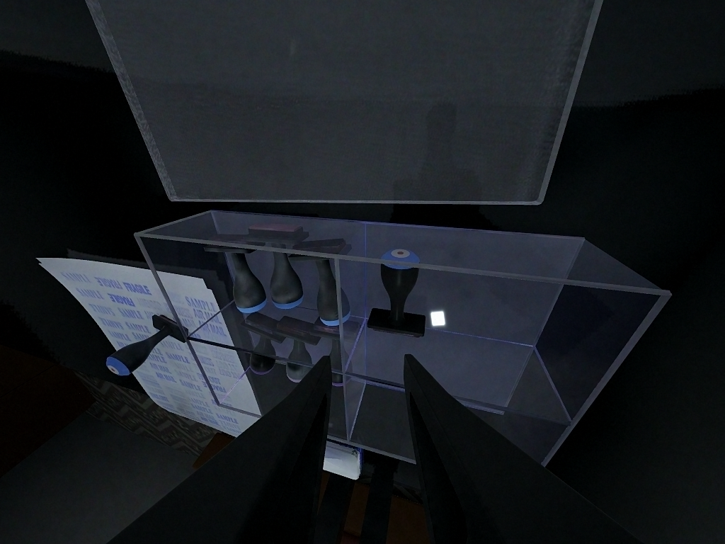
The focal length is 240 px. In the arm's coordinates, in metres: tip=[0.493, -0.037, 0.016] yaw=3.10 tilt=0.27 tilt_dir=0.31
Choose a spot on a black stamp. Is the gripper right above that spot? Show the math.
Black stamp: pixel (401, 288)
Spot straight below the gripper: (388, 295)
Error right in the picture: about 0.009 m
Error up in the picture: about 0.010 m
Picture right, in the arm's axes = (cos(yaw), sin(yaw)) = (cos(3.10), sin(3.10)) = (-0.999, 0.042)
Picture up, in the arm's axes = (-sin(yaw), cos(yaw)) = (-0.042, -0.999)
Move = error right * picture right + error up * picture up = 0.009 * (-0.999, 0.042) + 0.010 * (-0.042, -0.999) = (-0.009, -0.010) m
New position = tip + move = (0.493, -0.037) + (-0.009, -0.010) = (0.484, -0.047) m
Distance to move = sqrt((-0.009)^2 + (-0.010)^2) = 0.013 m
Lined up (within 0.02 m)? 0.013 < 0.02, so yes
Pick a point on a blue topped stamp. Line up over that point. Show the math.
Blue topped stamp: pixel (248, 295)
Spot straight below the gripper: (388, 295)
Error right in the picture: about -0.105 m
Error up in the picture: about -0.011 m
Picture right, in the arm's axes = (cos(yaw), sin(yaw)) = (cos(3.10), sin(3.10)) = (-0.999, 0.042)
Picture up, in the arm's axes = (-sin(yaw), cos(yaw)) = (-0.042, -0.999)
Move = error right * picture right + error up * picture up = -0.105 * (-0.999, 0.042) + (-0.011) * (-0.042, -0.999) = (0.105, 0.007) m
New position = tip + move = (0.493, -0.037) + (0.105, 0.007) = (0.598, -0.030) m
Distance to move = sqrt(0.105^2 + 0.007^2) = 0.105 m
Lined up before the move (within 0.02 m)? 0.105 >= 0.02, so no
